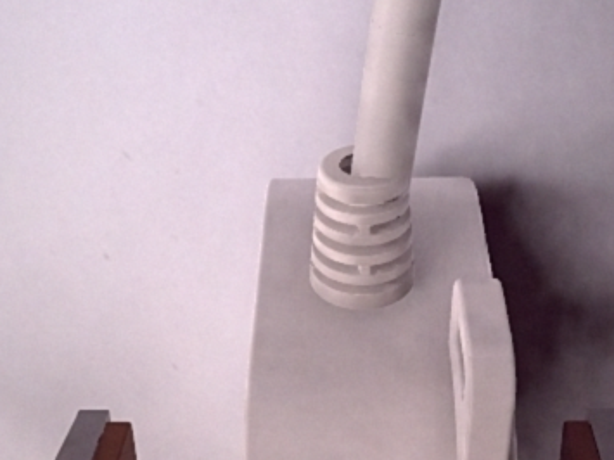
What's farther from the viewpoint: the spot at (170, 44) or the spot at (296, 279)? Looks like the spot at (170, 44).
In the actual world, the spot at (49, 365) is how far from the white power strip near (348, 360)? roughly 21.8 cm
Is the camera closer to the spot at (49, 365) than to the white power strip near (348, 360)? Return a boolean. false
